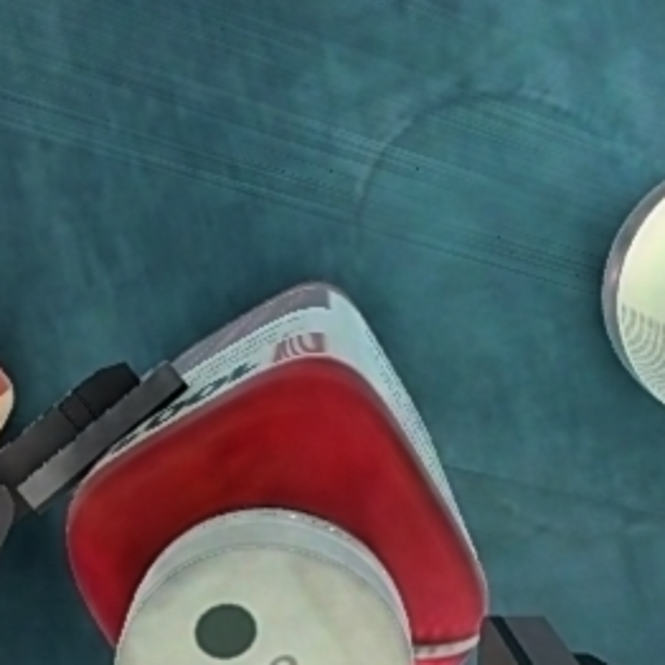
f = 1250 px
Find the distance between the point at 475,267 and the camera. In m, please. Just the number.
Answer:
0.339
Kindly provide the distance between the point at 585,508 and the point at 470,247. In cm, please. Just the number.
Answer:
7.8
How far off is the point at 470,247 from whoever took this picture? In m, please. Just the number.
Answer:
0.338
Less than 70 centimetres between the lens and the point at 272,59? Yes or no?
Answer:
Yes
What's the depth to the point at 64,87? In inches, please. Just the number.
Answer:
13.0
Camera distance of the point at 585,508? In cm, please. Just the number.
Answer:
34.7
